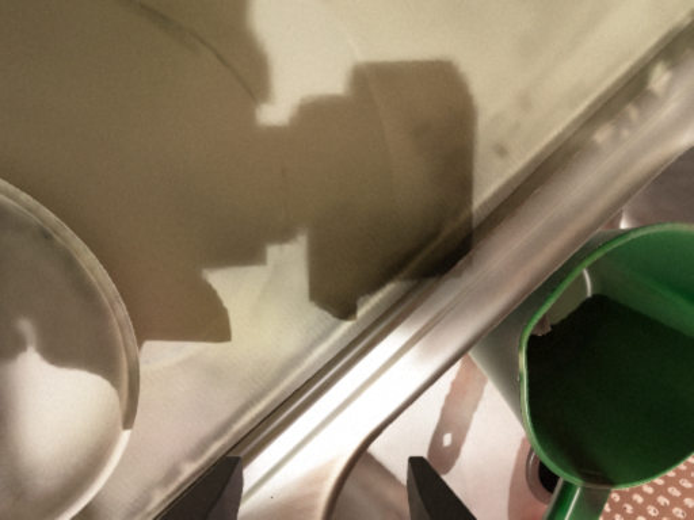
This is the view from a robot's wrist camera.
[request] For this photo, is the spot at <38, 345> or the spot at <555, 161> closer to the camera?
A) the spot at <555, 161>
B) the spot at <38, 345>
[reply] B
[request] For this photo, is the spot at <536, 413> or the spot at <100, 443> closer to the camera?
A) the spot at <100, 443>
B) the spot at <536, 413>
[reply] A
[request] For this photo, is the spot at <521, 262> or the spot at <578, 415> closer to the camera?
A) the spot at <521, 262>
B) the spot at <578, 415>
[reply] A
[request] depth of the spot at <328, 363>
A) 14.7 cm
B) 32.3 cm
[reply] A
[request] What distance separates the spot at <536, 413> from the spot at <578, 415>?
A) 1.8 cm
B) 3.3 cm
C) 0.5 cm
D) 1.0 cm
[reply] B
